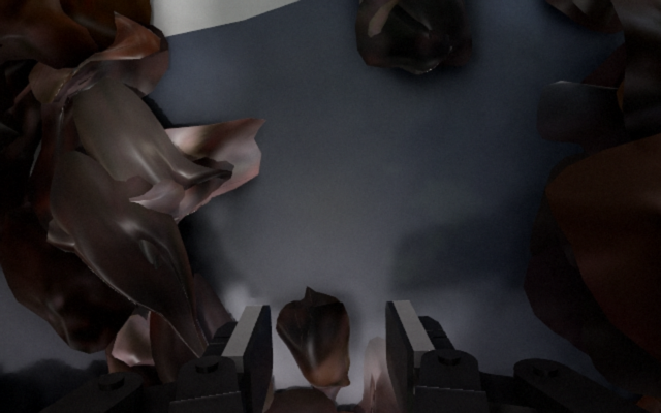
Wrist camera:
* **fingertip-to-spot at pixel (255,123) displacement:** Left 2.7 cm, up 6.3 cm and forward 5.2 cm
* **end effector lateral offset to the spot at pixel (512,43):** Right 6.9 cm
* **end effector aim correction toward the spot at pixel (515,11):** Right 7.0 cm and up 10.5 cm
* **approach-axis distance from the gripper tips to the spot at pixel (512,43):** 5.6 cm
* **fingertip approach offset of the spot at pixel (515,11):** 5.8 cm
